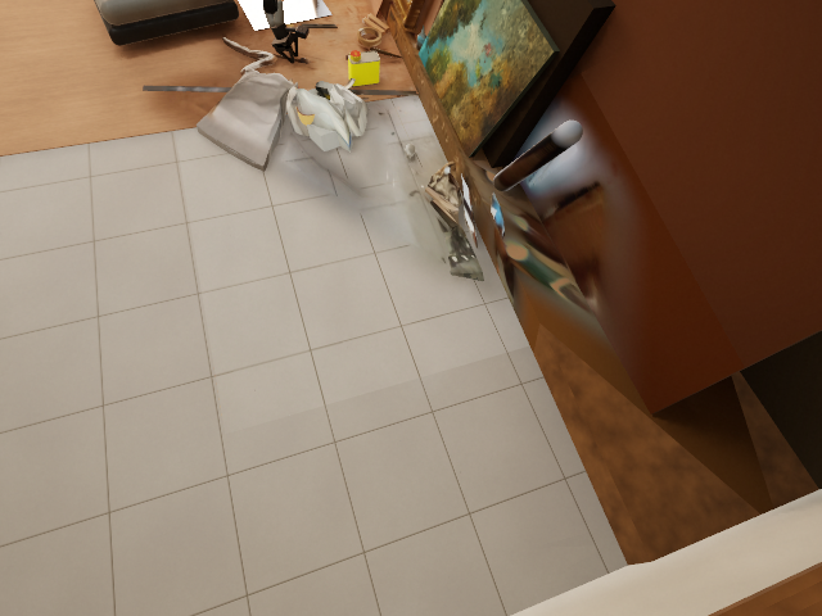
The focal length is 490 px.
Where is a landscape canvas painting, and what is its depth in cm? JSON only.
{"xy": [498, 57], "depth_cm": 155.0}
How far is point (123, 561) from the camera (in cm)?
111.4
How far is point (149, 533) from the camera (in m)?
1.145
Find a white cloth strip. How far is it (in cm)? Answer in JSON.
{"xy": [266, 55], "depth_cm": 195.3}
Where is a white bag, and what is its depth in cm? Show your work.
Position in the image: (346, 123)
Edge pixels: (289, 120), (367, 114)
Span in pixels = √((367 - 289)² + (120 - 114)²) = 78 px
Physical span ≈ 28.5 cm
Distance = focal length × physical span / span in pixels = 490 × 28.5 / 78 = 179.0 cm
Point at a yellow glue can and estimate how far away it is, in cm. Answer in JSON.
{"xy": [356, 71], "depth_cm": 187.8}
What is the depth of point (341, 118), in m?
1.684
